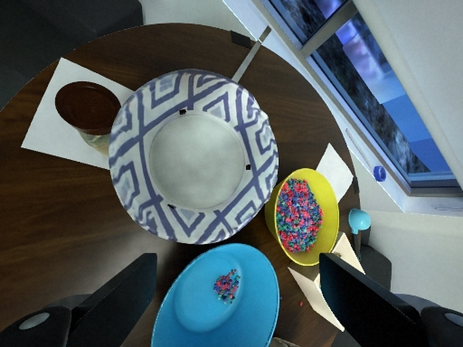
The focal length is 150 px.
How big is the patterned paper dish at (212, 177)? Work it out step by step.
Physical size ≈ 14.7 cm
Edges: (193, 68), (193, 243)
Apparent size = 243 - 68 = 175 px
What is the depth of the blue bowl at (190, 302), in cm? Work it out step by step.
Physical size ≈ 16.8 cm
Edges: (165, 295), (279, 295)
Apparent size = 279 - 165 = 114 px
Depth = focal length * physical size / apparent size = 150 * 16.8 / 114 = 22.1 cm
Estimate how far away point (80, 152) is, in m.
0.20
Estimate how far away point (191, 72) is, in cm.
12.8
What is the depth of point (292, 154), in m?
0.38
